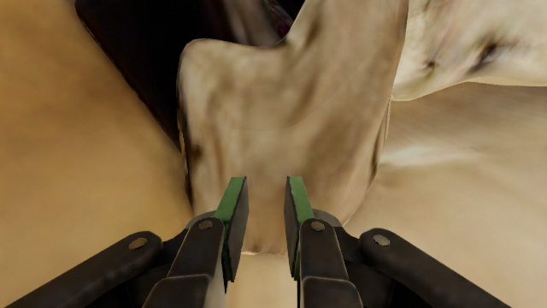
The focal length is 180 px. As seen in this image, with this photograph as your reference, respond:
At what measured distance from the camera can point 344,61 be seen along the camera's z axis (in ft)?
0.37

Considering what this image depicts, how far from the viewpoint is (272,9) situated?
19.0 centimetres

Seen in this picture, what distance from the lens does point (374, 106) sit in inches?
4.63

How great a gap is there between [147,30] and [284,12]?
0.461 feet

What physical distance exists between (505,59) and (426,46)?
76 millimetres

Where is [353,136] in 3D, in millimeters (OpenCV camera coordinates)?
(52, -11, 119)

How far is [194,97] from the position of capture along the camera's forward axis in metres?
0.17

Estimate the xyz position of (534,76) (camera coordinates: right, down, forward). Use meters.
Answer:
(0.220, -0.065, 0.154)

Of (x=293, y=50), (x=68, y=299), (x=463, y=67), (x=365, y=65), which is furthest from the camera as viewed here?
(x=463, y=67)

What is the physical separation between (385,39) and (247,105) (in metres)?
0.10

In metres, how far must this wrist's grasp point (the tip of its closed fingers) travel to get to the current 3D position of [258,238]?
0.10

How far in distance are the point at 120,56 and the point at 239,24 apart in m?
0.13

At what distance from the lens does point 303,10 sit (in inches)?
5.76

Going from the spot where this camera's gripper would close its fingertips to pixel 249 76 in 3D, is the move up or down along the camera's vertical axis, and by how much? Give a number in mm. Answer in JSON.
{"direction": "up", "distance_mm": 84}

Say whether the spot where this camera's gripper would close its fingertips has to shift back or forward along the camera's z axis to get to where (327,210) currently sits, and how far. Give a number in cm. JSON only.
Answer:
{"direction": "forward", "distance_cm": 4.0}

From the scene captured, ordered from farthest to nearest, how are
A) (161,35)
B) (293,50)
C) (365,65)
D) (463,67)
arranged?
(161,35), (463,67), (293,50), (365,65)

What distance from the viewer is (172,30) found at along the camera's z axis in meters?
0.18

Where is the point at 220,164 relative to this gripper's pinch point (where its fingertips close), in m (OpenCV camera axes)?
(-0.047, -0.013, 0.069)

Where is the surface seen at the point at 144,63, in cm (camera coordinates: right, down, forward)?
(-13.6, -9.5, 19.2)

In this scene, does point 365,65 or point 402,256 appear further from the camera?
point 365,65

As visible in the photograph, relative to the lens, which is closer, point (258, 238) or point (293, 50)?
point (293, 50)

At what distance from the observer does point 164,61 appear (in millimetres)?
191

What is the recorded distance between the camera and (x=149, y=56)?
7.43 inches

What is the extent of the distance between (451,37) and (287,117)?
5.49 inches

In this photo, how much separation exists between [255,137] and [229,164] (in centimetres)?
4.0

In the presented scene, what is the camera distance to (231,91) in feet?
0.48

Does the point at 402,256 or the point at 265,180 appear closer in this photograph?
the point at 402,256
